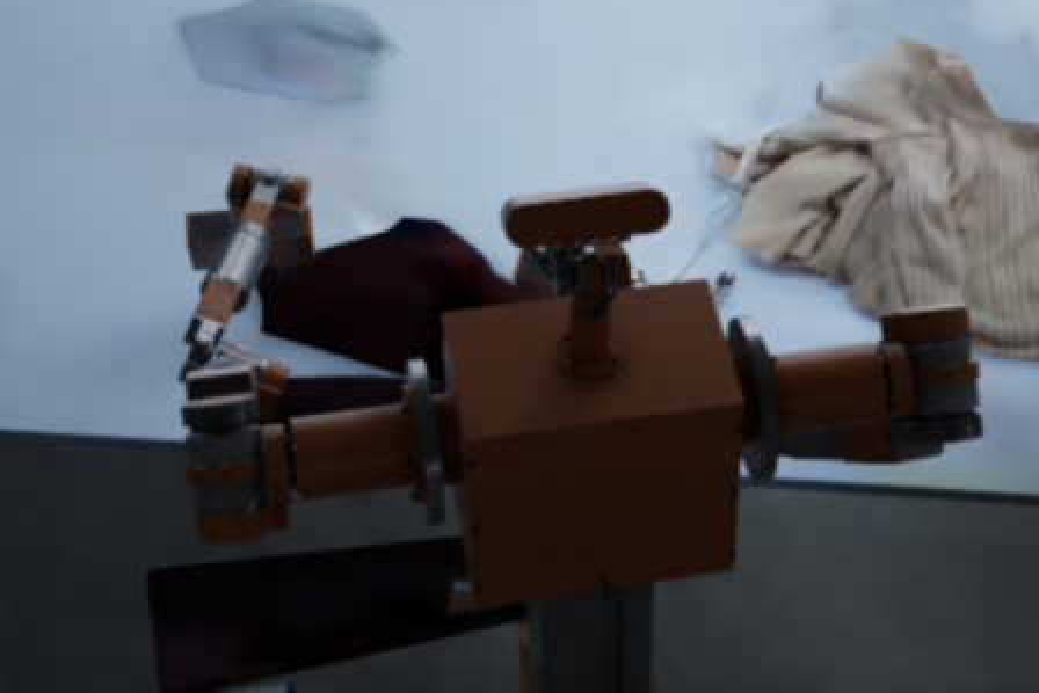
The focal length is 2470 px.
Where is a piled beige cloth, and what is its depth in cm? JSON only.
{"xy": [887, 107], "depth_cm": 338.8}
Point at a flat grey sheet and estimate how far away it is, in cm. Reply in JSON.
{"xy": [311, 63], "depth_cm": 362.3}
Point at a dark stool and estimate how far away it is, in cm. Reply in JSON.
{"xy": [425, 603], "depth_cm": 320.2}
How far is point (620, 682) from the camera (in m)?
2.640
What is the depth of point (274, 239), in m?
3.141
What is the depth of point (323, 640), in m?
3.159
